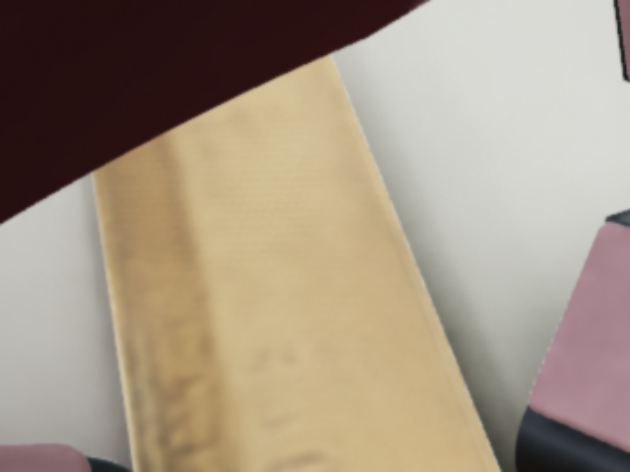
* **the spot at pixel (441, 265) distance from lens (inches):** 7.0
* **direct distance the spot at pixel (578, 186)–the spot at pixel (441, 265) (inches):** 0.9
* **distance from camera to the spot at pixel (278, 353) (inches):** 6.3
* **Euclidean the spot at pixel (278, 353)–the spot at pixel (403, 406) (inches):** 0.7
